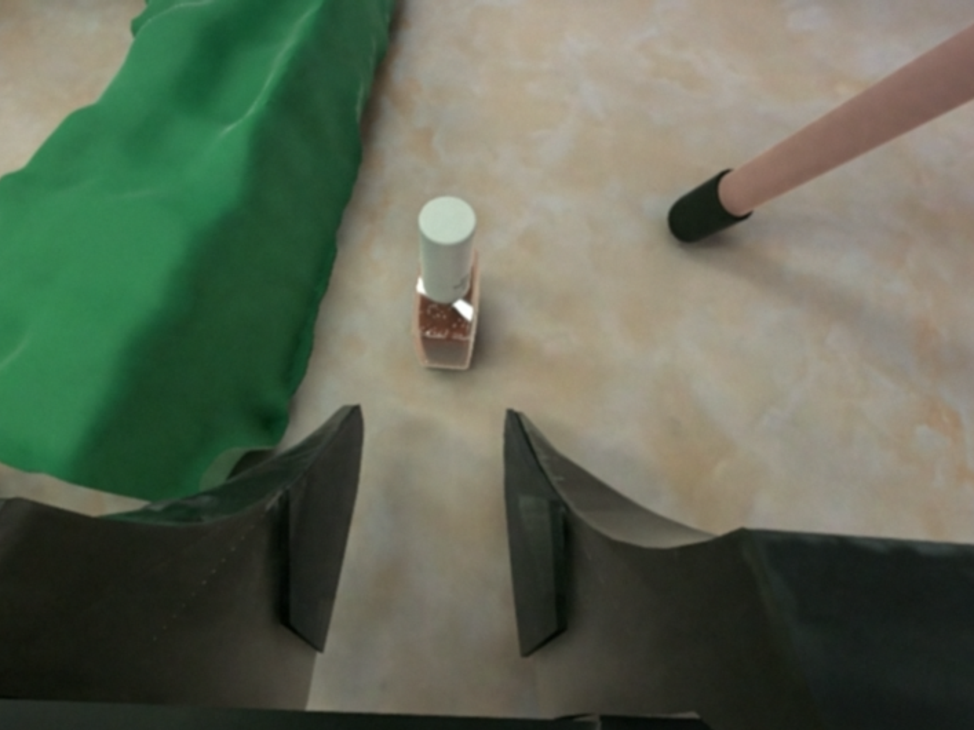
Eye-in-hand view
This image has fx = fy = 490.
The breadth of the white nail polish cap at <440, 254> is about 0.015 m.
